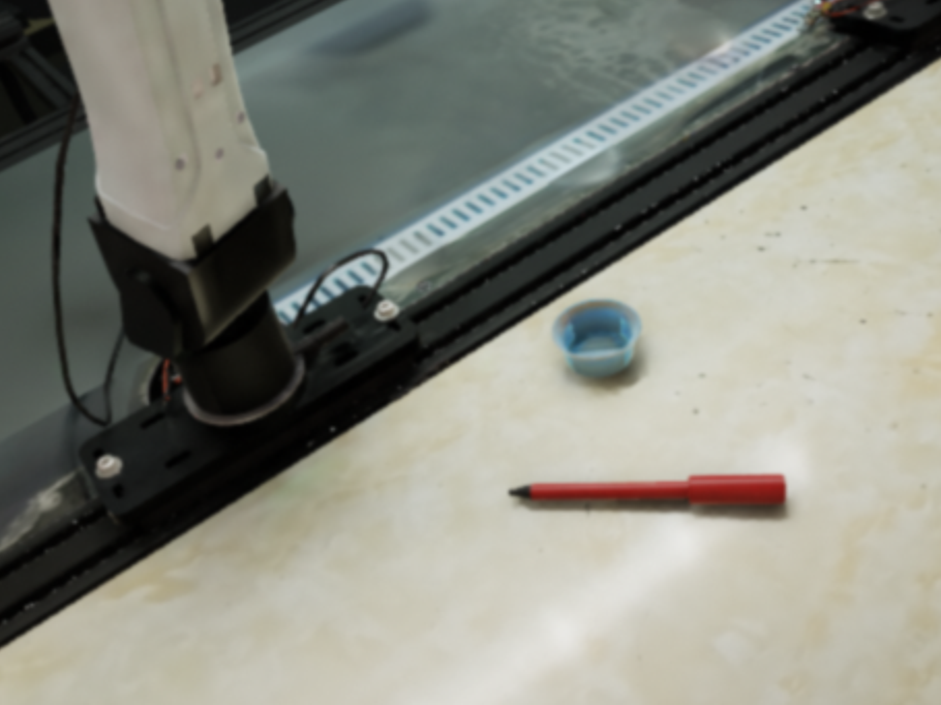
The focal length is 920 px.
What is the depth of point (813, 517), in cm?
41.6
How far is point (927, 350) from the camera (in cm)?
46.7
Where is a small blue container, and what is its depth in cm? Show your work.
Pixel: (584, 331)
Opposite edges: (552, 338), (636, 338)
Apparent size = 636 - 552 = 84 px
Actual size ≈ 4.5 cm
Depth = focal length · actual size / apparent size = 920 · 4.5 / 84 = 49.3 cm
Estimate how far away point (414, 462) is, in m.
0.495
